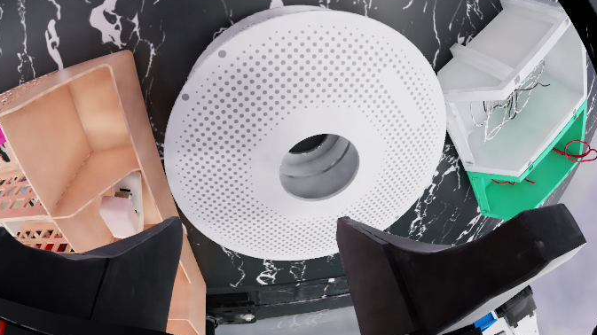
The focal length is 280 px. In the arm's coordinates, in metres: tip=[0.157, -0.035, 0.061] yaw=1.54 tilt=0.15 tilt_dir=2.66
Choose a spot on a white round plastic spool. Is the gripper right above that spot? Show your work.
White round plastic spool: pixel (239, 151)
Where the gripper would land: (252, 169)
Gap right in the image ≈ -0.008 m
Gap up in the image ≈ 0.014 m
Image right, in the arm's axes = (cos(yaw), sin(yaw)) = (cos(1.54), sin(1.54)) = (0.031, 1.000)
Image up, in the arm's axes = (-sin(yaw), cos(yaw)) = (-1.000, 0.031)
Move = gap right × image right + gap up × image up = -0.008 × (0.031, 1.000) + 0.014 × (-1.000, 0.031) = (-0.014, -0.008) m
New position = tip + move = (0.157, -0.035) + (-0.014, -0.008) = (0.143, -0.043) m
Length of the move = √((-0.014)² + (-0.008)²) = 0.016 m
Lined up (within 0.02 m)? 0.016 < 0.02, so yes
